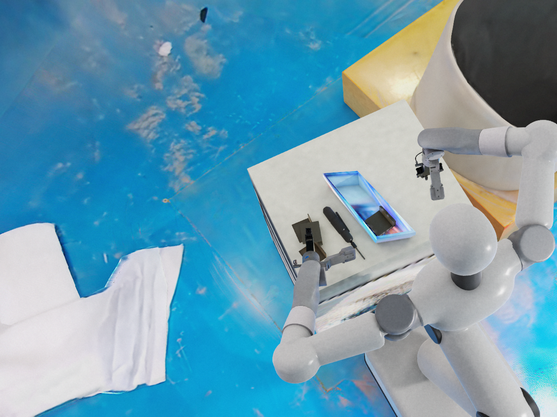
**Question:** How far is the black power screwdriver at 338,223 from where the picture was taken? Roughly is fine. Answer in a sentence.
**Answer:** It's 2.5 m away.

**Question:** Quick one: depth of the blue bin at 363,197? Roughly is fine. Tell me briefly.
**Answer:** Somewhere near 2.5 m.

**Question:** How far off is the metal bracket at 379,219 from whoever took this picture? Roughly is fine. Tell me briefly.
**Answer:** 2.5 m from the camera.

